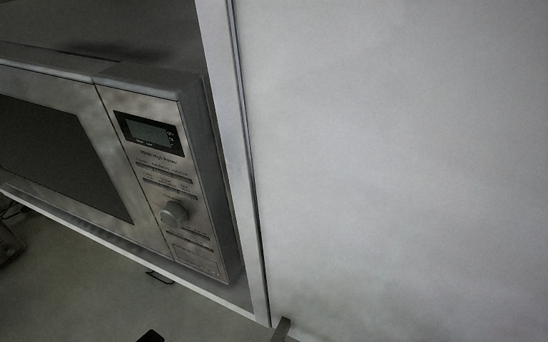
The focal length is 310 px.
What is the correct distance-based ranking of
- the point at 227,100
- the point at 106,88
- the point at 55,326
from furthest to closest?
the point at 55,326, the point at 106,88, the point at 227,100

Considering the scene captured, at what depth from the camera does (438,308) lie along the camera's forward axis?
8.46 inches

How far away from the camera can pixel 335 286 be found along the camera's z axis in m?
0.259

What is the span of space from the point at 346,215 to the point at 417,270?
5.8 centimetres

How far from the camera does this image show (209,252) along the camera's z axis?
1.164ft

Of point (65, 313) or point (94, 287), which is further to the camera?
point (94, 287)

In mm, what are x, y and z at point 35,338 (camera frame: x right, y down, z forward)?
(-665, 468, 873)

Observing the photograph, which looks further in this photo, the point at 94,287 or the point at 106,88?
the point at 94,287

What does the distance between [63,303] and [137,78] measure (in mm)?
1002

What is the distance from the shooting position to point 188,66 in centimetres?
25.4

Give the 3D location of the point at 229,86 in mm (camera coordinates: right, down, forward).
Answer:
(-25, -48, 178)

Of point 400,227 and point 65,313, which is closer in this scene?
point 400,227

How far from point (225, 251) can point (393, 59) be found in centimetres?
28.1

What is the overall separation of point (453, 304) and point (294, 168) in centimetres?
13.8

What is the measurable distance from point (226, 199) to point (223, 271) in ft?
0.325

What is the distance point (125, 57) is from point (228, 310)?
2.643ft

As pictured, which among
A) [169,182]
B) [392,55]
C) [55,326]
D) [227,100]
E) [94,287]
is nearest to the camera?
[392,55]

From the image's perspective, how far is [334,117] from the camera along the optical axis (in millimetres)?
162

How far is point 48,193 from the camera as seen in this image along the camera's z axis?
484 mm

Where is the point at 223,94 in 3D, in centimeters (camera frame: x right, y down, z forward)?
(-2.9, -4.5, 18.4)

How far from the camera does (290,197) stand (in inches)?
8.56

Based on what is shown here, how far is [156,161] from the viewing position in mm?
286

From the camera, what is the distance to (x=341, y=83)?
0.488 ft
